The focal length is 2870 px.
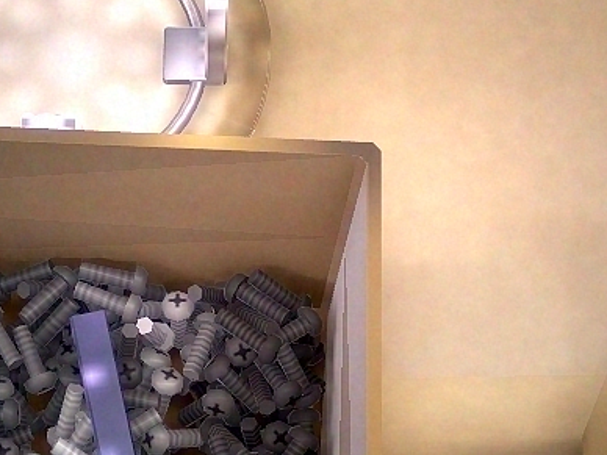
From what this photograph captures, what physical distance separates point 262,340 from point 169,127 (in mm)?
80

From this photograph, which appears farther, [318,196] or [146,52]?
[146,52]

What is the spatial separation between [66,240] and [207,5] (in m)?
0.069

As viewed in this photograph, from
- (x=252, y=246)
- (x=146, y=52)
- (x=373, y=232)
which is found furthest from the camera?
(x=146, y=52)

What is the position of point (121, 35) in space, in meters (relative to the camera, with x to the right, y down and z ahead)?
(-0.050, -0.052, 0.782)

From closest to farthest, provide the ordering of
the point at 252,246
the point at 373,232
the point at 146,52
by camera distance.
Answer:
the point at 373,232, the point at 252,246, the point at 146,52

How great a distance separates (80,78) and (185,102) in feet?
0.098

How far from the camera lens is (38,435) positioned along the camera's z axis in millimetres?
746

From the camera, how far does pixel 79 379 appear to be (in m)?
0.726

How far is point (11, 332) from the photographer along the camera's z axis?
28.83 inches

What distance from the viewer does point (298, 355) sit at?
2.394 feet

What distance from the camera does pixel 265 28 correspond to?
30.76 inches

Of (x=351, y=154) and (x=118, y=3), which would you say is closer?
(x=351, y=154)

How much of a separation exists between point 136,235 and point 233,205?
0.111 ft

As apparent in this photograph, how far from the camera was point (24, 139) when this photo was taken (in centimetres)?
66.6

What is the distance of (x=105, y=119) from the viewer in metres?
0.775

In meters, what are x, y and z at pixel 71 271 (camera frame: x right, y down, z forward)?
(-0.059, 0.011, 0.730)

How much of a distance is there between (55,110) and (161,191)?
93 mm

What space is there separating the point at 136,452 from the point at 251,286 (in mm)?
51

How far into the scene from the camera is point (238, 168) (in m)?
0.676

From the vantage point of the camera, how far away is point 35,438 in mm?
745

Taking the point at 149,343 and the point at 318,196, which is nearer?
the point at 318,196

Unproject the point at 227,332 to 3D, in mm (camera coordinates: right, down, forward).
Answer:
(-19, 27, 737)
